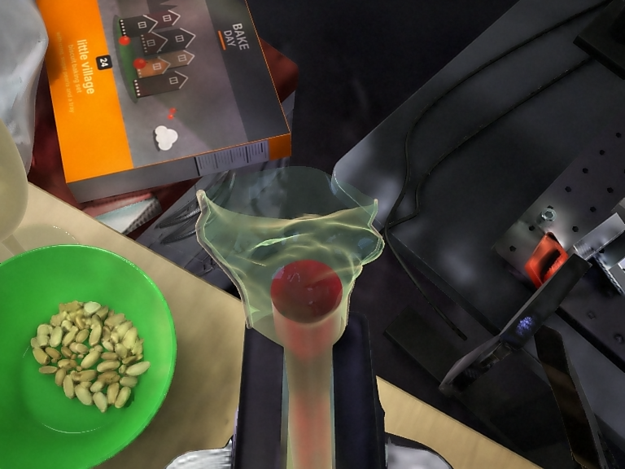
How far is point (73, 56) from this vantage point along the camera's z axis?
78.1cm

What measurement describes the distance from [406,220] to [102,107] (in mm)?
410

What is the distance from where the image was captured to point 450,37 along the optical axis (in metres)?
1.613

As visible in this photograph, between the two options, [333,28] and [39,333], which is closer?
[39,333]

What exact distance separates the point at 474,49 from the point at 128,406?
43.1cm

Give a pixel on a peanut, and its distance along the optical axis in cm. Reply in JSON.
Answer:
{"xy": [66, 365], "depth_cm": 49.0}

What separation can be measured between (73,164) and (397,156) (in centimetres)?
37.0

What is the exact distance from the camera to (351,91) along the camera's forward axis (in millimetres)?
1528

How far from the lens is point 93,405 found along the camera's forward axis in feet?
1.594

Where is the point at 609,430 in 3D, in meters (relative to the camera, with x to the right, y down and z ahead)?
(0.219, 0.144, 0.486)

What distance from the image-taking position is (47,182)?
763mm

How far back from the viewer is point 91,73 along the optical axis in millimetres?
773

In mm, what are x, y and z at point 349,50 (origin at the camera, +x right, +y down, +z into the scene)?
(88, -440, 1575)

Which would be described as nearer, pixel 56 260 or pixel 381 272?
pixel 56 260

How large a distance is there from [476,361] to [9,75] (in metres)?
0.570

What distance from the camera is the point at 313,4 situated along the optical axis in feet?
5.325

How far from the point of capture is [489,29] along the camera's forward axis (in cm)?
62.2

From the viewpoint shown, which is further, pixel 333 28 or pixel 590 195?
pixel 333 28
